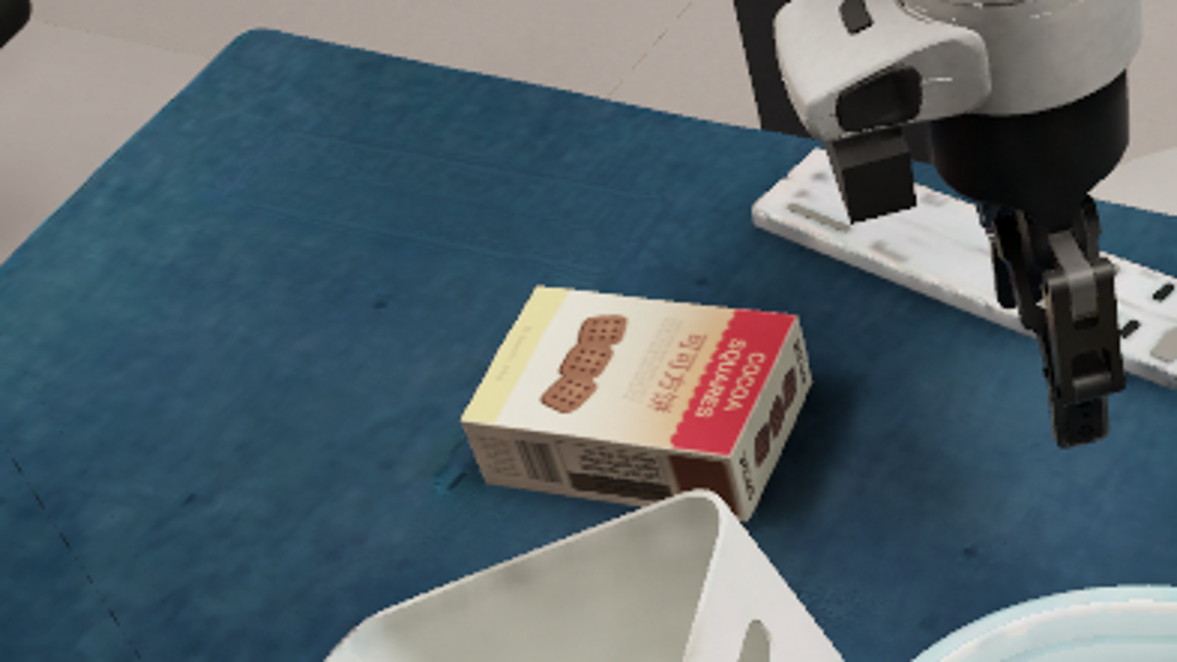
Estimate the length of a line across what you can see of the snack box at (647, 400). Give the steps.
Actual size ~ 16.0 cm
Endpoints: (485, 379), (796, 421)
Apparent size = sqrt((796 - 485)**2 + (421 - 379)**2) = 314 px
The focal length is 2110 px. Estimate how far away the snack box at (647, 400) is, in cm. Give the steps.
Distance from the camera = focal length * actual size / apparent size = 2110 * 16.0 / 314 = 107.5 cm
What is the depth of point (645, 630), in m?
0.880
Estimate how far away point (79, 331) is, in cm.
126.4
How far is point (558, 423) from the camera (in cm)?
104.7
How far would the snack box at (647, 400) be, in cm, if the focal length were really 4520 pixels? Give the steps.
Distance from the camera = focal length * actual size / apparent size = 4520 * 16.0 / 314 = 230.3 cm
